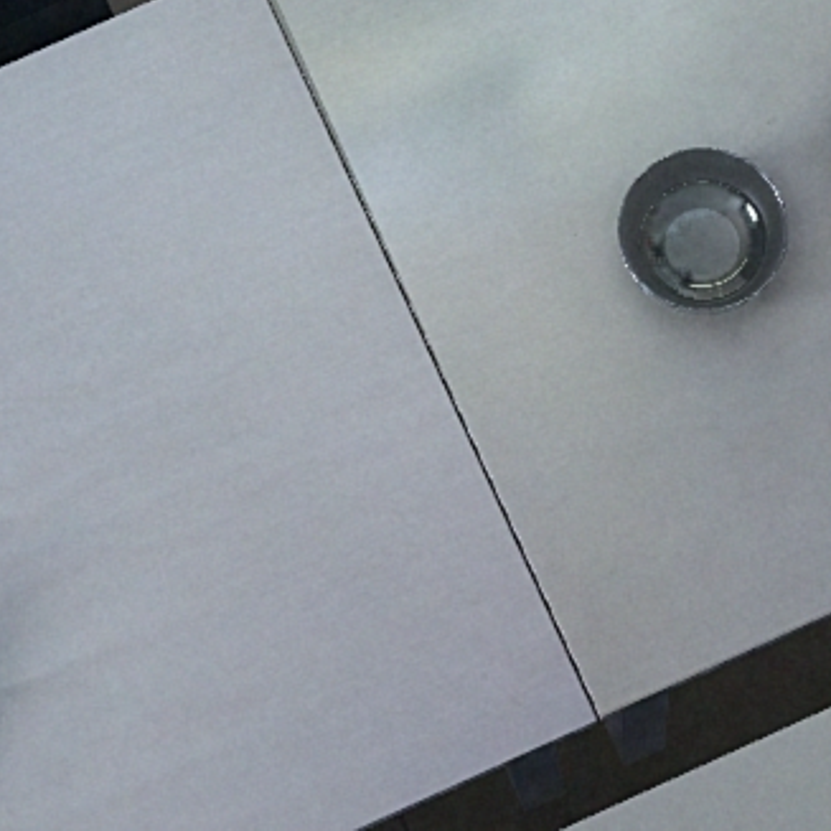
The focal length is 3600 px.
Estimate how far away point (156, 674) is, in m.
2.855
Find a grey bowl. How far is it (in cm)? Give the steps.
Position in the image: (679, 247)
Edges: (643, 290), (763, 170)
Span in pixels = √((763 - 643)² + (290 - 170)²) = 170 px
True span ≈ 13.7 cm
Distance = focal length · true span / span in pixels = 3600 · 13.7 / 170 = 290.1 cm
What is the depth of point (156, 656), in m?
2.858
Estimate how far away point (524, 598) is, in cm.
285.1
